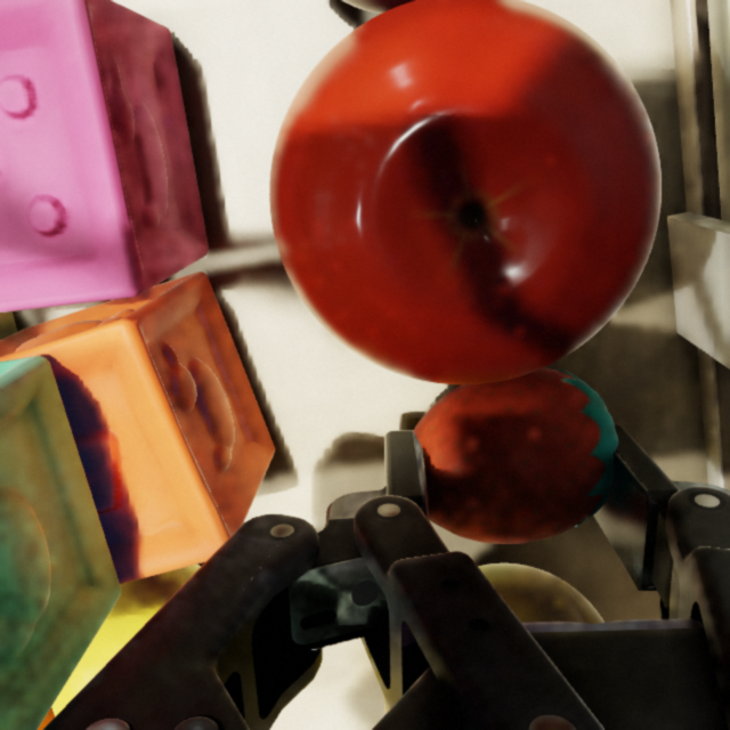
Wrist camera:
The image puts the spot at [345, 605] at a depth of 12.1 cm.
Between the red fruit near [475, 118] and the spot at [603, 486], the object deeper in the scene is the spot at [603, 486].
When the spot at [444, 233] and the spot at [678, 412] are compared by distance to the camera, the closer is the spot at [444, 233].
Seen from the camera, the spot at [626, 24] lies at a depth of 16.2 cm.
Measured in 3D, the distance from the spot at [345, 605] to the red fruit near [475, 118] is 8.2 cm.
